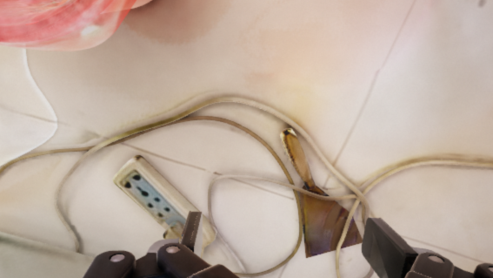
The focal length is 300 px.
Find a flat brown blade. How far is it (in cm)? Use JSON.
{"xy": [324, 236], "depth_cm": 45.2}
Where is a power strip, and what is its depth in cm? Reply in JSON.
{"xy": [152, 193], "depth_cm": 42.6}
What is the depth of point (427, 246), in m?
0.444
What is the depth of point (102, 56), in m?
0.380
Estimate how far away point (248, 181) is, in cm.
43.2
